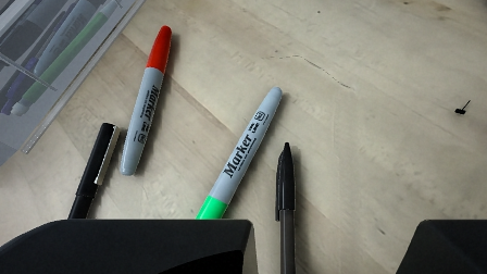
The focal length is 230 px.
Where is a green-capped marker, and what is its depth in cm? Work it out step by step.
Position in the image: (236, 164)
Endpoints: (218, 199), (277, 87)
Size in pixels = √((277 - 218)² + (199 - 87)²) = 127 px
True size ≈ 8.5 cm
Distance from the camera = focal length · true size / size in pixels = 230 · 8.5 / 127 = 15.4 cm
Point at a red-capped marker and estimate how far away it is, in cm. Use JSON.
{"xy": [149, 99], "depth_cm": 17.7}
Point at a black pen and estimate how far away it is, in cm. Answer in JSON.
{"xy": [82, 209], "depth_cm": 15.6}
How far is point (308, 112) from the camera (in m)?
0.165
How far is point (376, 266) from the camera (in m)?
0.126
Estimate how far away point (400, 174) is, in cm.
14.1
